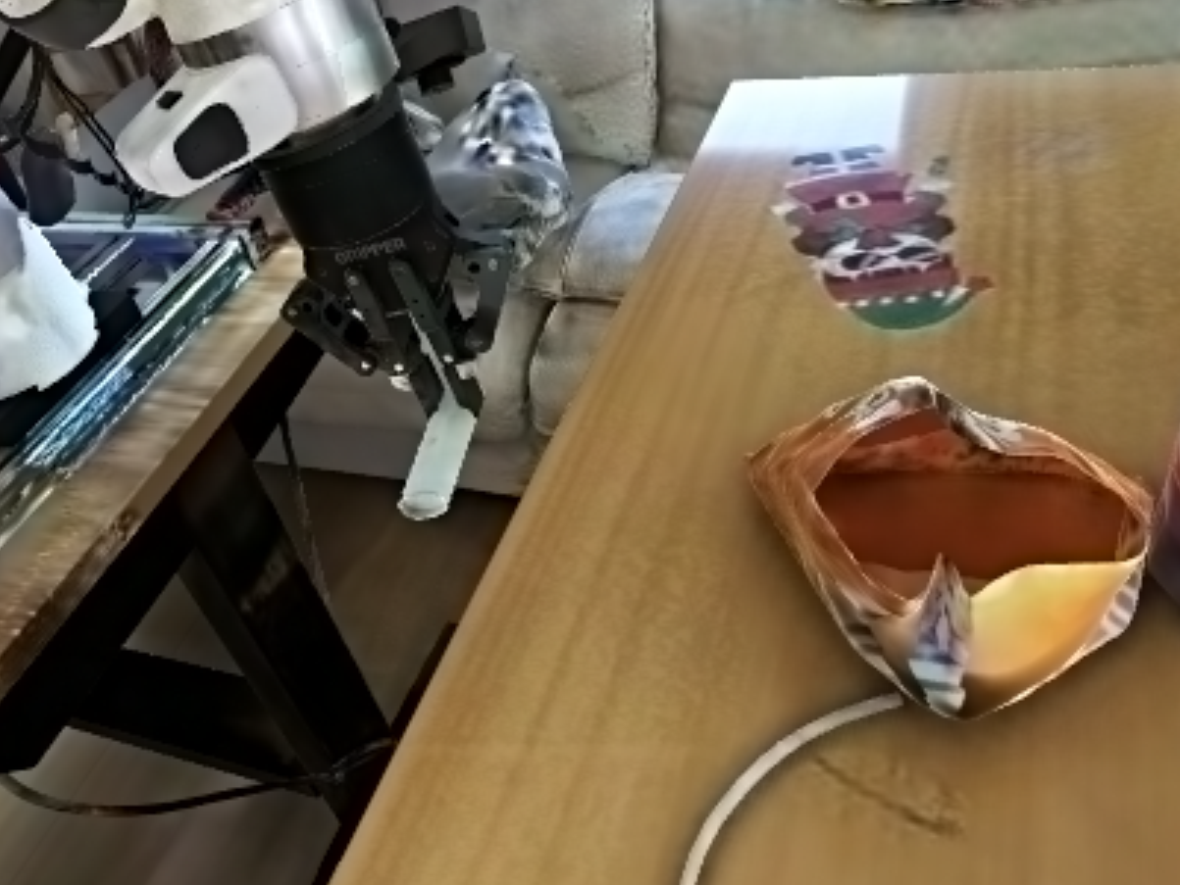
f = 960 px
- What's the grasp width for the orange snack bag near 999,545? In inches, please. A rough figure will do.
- 3in.
